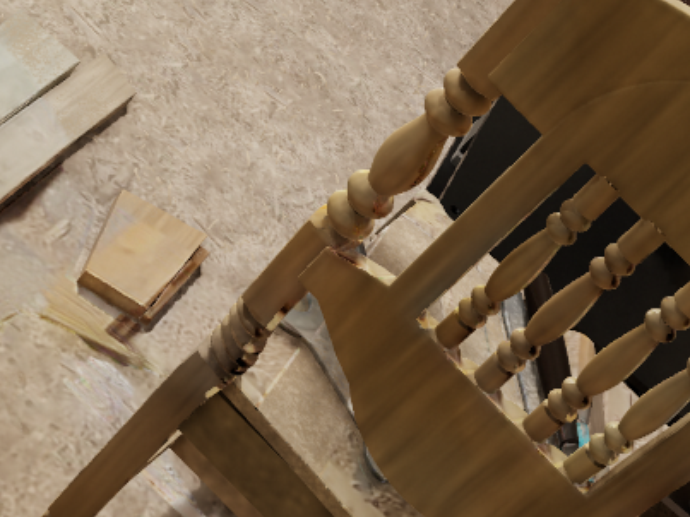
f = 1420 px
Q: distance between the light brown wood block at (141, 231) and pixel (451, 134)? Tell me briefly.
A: Estimated: 85.0 centimetres.
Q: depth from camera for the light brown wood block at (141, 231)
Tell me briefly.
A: Roughly 174.4 centimetres.
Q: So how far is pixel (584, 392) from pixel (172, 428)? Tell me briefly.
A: Around 35.4 centimetres, point to point.
